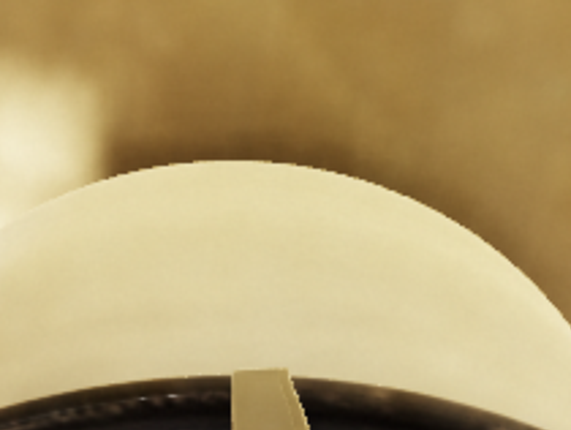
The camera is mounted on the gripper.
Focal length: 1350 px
| which farther the surface at (x=531, y=1) vs the surface at (x=493, y=368) | surface at (x=531, y=1) |
| the surface at (x=463, y=202) depth (m) | 0.355 |
| measured depth of the surface at (x=414, y=420) (m) | 0.206 |
| closer to viewer the surface at (x=371, y=325) vs the surface at (x=213, y=178) | surface at (x=371, y=325) |
| measured depth of the surface at (x=267, y=412) (m) | 0.150 |
